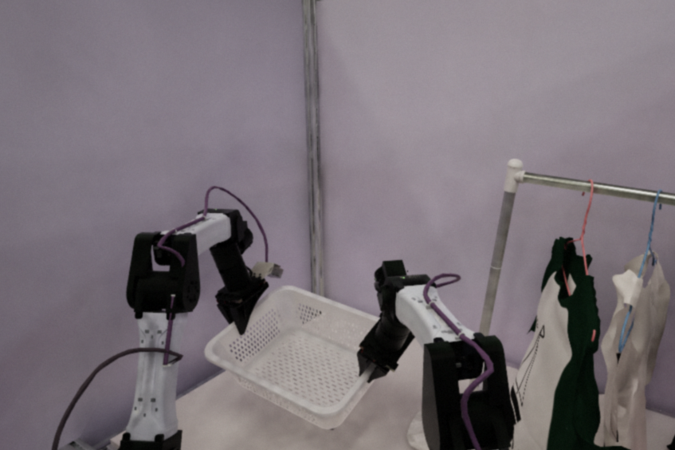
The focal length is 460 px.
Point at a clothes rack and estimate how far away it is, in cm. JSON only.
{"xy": [505, 215], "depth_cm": 90.2}
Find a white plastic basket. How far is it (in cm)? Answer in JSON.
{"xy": [290, 310], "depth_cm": 114.6}
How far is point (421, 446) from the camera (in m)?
0.902
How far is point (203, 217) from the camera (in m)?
0.868
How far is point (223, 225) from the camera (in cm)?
92.0
